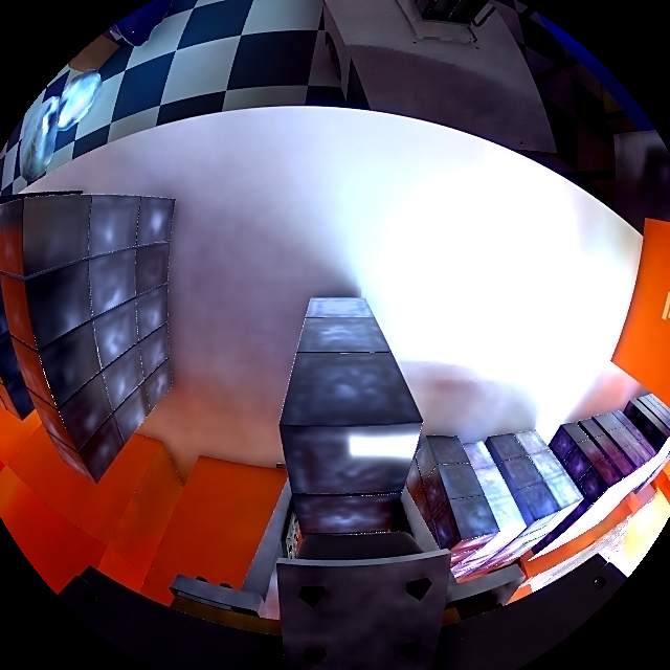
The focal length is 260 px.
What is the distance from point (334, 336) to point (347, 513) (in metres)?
0.084

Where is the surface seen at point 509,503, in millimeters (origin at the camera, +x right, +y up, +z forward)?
(179, -173, 189)

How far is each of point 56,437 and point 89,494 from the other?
0.169m

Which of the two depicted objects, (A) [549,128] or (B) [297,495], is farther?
(A) [549,128]

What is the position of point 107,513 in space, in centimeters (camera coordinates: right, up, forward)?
(-25.3, -19.8, 16.3)

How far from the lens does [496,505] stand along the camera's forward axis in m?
0.190

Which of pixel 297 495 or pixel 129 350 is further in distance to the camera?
pixel 129 350

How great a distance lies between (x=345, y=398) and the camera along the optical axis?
0.084m

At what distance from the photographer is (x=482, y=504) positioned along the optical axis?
0.593ft

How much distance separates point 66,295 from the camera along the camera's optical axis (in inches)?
3.46

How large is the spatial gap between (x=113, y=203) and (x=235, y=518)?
29.8 cm

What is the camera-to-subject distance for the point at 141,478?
0.221 m

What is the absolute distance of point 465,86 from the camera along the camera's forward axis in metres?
0.378

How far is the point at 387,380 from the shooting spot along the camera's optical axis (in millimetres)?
94

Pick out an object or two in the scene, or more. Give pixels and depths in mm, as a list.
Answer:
- pack (332,440): 74 mm
- gridded slab (109,331): 133 mm

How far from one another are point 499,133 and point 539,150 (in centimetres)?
14.1

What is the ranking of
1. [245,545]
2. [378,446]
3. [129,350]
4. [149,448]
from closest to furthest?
[378,446] → [129,350] → [245,545] → [149,448]

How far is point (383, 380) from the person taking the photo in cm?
9.4
